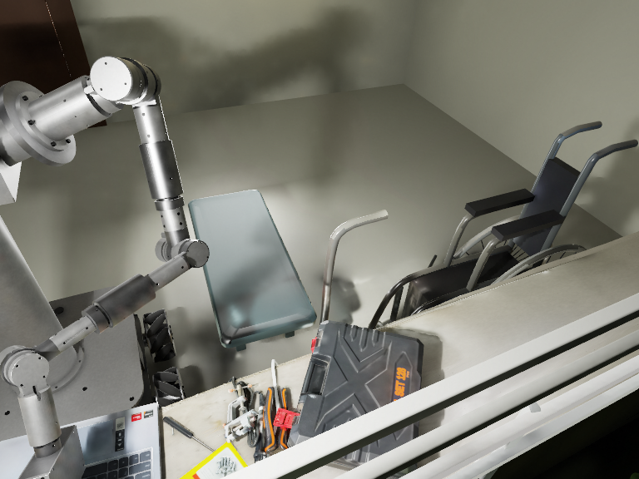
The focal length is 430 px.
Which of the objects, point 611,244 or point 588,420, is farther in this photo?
point 611,244

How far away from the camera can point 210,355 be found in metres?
1.645

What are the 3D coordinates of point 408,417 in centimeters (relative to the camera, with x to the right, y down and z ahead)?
(8.2, 16.5, 40.2)

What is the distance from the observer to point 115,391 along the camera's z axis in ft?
3.964

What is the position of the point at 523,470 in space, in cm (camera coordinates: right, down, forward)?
(58.2, 65.8, 123.8)

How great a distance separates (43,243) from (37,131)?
4.970 ft

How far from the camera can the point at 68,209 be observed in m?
2.265

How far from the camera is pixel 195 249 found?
922 millimetres

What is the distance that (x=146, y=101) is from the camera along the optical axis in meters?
0.868

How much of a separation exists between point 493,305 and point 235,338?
0.755 m

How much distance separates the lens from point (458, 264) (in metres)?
1.425

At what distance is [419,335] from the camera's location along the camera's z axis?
110.5 cm

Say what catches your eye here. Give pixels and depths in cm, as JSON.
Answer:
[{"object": "grey clamp", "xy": [240, 422], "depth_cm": 87.5}]

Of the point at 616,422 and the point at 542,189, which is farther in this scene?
the point at 616,422

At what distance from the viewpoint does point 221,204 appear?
1841 millimetres

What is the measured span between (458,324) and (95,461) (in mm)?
871

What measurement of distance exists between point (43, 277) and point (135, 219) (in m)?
0.495

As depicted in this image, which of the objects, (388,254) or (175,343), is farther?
(388,254)
